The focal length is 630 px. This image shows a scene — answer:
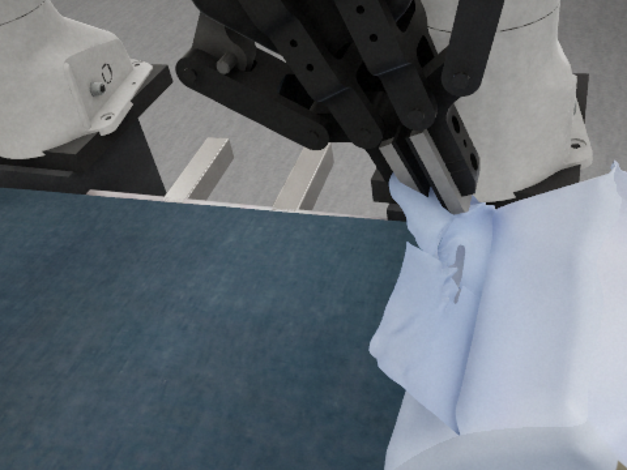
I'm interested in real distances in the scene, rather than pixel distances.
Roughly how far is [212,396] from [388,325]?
11.38 inches

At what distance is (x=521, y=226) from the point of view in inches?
9.05

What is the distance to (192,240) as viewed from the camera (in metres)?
0.572

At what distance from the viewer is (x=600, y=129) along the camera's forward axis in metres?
1.855

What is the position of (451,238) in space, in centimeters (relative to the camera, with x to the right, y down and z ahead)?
(5.0, 0.1, 22.8)

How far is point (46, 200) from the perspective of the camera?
0.660m

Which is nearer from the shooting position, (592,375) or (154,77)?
(592,375)

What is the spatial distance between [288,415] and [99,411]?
0.137 m

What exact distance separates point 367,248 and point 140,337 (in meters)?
0.197

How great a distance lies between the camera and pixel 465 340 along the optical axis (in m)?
0.202

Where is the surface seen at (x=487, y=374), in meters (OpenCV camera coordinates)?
(0.052, 0.041, 0.188)

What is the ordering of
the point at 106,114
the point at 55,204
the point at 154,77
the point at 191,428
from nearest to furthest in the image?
the point at 191,428
the point at 55,204
the point at 106,114
the point at 154,77

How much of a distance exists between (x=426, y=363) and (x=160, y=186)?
2.365 feet

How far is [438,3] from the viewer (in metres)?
0.447

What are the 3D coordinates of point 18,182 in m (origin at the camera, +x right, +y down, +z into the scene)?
(-0.342, -0.061, 0.730)

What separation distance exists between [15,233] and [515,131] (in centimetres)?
47.8

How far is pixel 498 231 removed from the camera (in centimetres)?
23.8

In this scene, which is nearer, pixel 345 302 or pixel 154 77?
pixel 345 302

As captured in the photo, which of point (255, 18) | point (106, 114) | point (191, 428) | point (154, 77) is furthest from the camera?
point (154, 77)

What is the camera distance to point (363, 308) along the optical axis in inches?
18.87

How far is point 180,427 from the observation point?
1.391 feet

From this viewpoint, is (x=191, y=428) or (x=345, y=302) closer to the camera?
(x=191, y=428)

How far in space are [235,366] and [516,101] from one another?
0.288m
